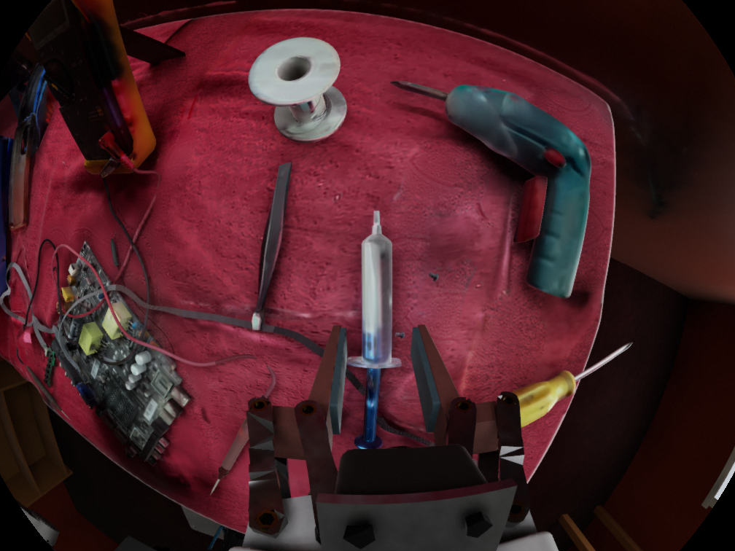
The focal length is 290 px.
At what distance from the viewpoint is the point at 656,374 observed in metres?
0.958

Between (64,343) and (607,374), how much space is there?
1.694m

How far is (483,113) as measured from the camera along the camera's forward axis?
0.481ft

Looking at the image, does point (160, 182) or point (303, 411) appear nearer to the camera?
point (303, 411)

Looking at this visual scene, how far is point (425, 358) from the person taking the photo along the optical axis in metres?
0.130

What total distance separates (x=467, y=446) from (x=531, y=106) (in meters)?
0.188

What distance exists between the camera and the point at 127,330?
18.3 cm

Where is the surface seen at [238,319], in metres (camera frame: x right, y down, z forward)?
(-0.089, 0.031, 0.184)

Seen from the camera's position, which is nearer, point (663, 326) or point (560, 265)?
point (560, 265)

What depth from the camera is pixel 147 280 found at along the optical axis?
182mm

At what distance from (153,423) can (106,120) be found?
247 mm

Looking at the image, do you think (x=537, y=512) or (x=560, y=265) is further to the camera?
(x=537, y=512)

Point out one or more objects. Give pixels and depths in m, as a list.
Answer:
- dark grey tweezers (278, 198): 0.181 m
- syringe (371, 341): 0.171 m
- white wire spool (314, 102): 0.156 m
- yellow multimeter (95, 124): 0.125 m
- yellow screwdriver (532, 399): 0.168 m

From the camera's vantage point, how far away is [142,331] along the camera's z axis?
0.180 m

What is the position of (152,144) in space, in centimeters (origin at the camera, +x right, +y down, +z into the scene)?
(-17.6, -10.7, 17.3)

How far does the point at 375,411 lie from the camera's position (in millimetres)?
179

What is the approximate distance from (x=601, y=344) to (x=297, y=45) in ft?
4.648

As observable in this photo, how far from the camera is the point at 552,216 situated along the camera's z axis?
6.22 inches
